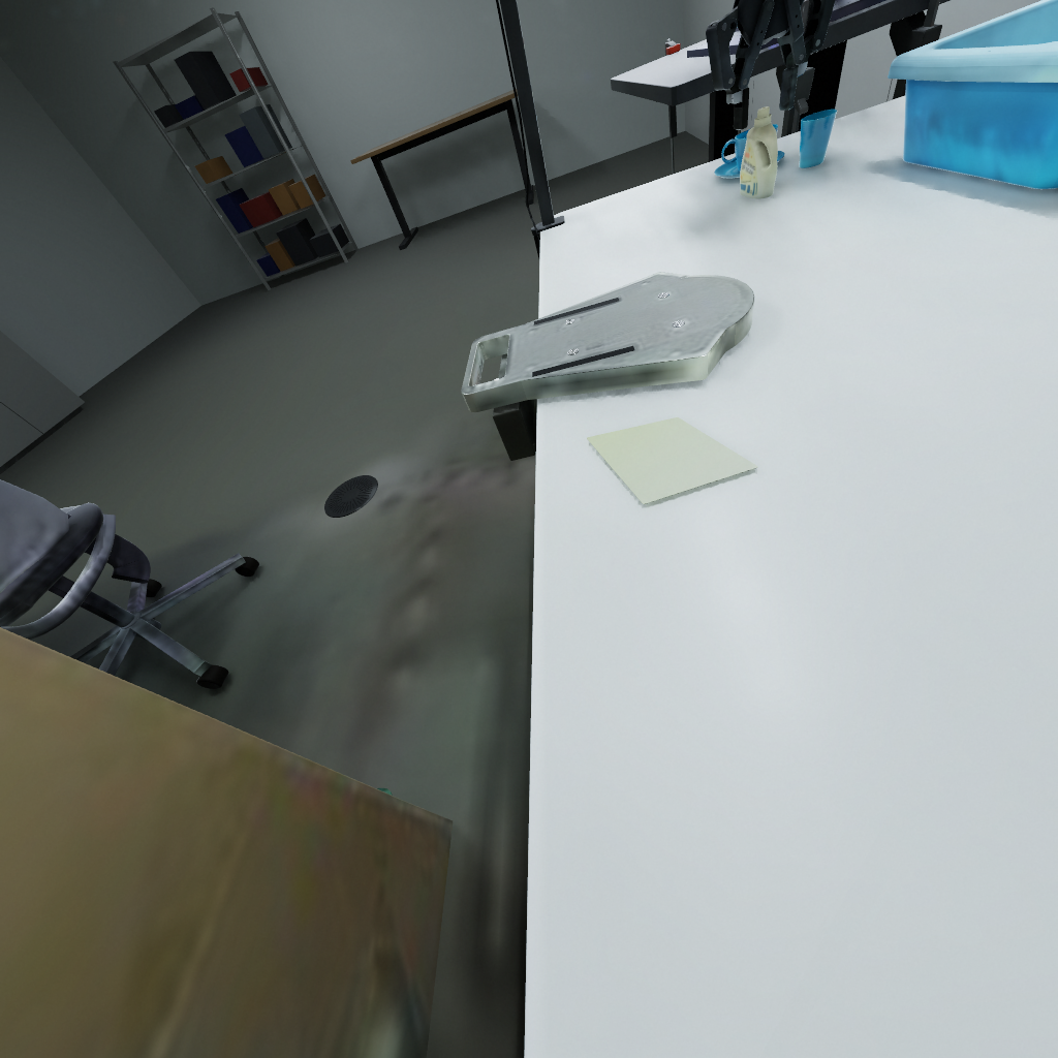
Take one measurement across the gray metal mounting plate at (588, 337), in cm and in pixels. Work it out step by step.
Real size ≈ 28.2 cm
Edges: (472, 412), (750, 287)
Size in pixels = √((750 - 472)² + (412 - 287)²) = 305 px
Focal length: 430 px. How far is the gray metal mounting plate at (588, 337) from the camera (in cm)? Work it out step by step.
Distance = focal length · real size / size in pixels = 430 · 28.2 / 305 = 39.8 cm
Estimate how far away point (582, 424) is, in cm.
36.1
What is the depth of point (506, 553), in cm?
118.1
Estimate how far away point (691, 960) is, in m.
0.144
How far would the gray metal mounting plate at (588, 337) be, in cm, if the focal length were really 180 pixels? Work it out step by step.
Distance = focal length · real size / size in pixels = 180 · 28.2 / 305 = 16.6 cm
